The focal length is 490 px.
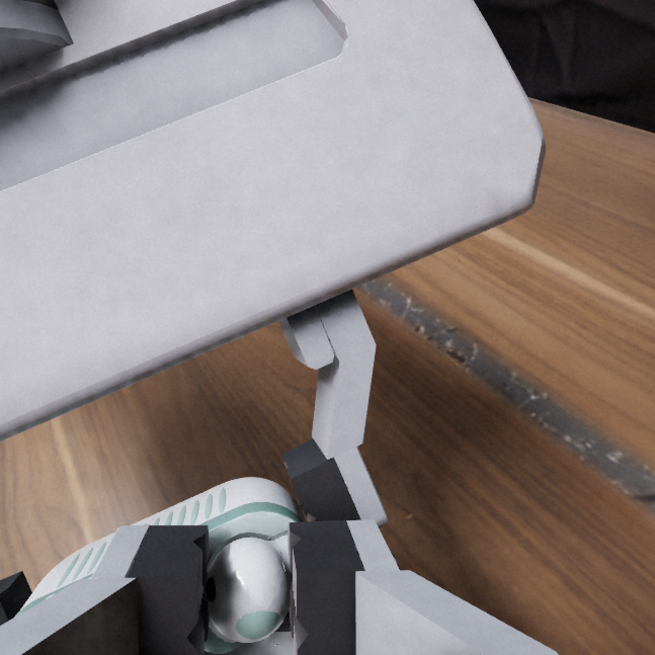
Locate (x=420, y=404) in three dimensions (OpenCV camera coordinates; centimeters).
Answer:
(5.3, 4.4, 30.5)

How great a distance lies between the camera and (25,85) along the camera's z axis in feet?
0.251

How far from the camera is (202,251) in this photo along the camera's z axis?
0.270 ft

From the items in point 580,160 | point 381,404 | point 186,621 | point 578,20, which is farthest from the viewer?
point 578,20

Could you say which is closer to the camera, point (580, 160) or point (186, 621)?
point (186, 621)

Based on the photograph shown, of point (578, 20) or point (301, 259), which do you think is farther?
point (578, 20)

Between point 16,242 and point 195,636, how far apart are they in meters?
0.067

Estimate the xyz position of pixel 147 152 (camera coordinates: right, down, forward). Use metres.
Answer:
(-0.031, -0.030, 0.080)

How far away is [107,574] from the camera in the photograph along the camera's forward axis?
0.066 metres

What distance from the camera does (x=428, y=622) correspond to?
6.0 cm

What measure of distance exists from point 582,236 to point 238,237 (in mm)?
352

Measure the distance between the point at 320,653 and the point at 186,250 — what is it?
64mm

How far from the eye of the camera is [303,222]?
85 millimetres

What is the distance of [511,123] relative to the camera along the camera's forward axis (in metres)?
0.093

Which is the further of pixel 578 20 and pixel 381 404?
pixel 578 20

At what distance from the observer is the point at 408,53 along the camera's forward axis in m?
0.089

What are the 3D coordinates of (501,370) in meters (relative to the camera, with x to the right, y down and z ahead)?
(0.101, 0.024, 0.314)

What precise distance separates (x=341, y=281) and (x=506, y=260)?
309 millimetres

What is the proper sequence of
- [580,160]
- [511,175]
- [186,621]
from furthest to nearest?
[580,160] > [511,175] > [186,621]

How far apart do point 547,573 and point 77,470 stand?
0.267m

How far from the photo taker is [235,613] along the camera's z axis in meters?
0.077

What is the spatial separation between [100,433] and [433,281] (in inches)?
10.07

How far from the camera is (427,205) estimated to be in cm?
9.0
